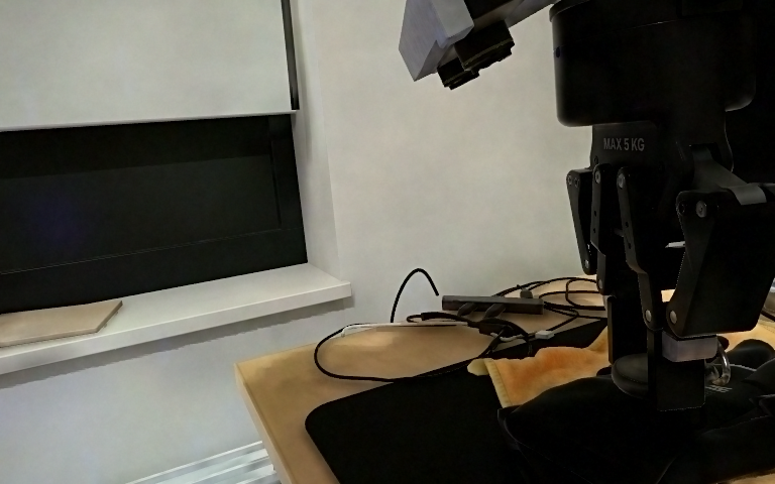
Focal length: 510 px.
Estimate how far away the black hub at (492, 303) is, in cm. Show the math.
Actual size ≈ 11.4 cm
Opposite edges: (442, 308), (542, 300)
Size in pixels = √((542 - 442)² + (308 - 300)²) = 100 px
Distance from the camera = focal length · actual size / size in pixels = 510 · 11.4 / 100 = 58.1 cm
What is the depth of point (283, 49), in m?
0.73
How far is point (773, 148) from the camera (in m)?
0.51
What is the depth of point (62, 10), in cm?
61.4
